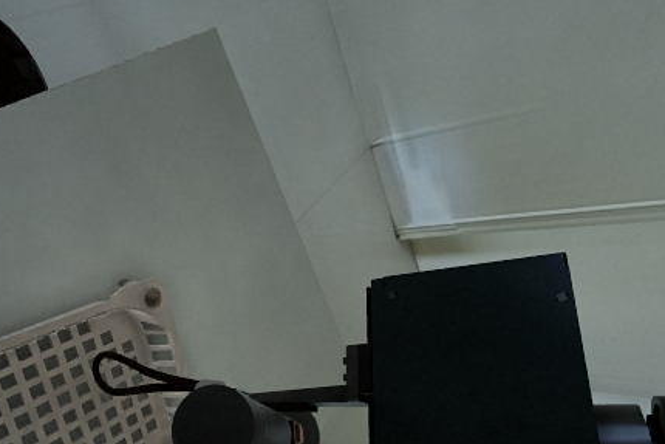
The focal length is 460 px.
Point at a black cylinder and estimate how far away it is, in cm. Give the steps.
Pixel: (225, 430)
Endpoints: (171, 428), (262, 428)
Size in pixels = 262 - 171 = 91 px
Actual size ≈ 3.0 cm
Depth = focal length * actual size / size in pixels = 460 * 3.0 / 91 = 15.2 cm
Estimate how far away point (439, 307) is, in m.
0.205
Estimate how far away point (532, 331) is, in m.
0.184
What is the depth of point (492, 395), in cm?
18.4
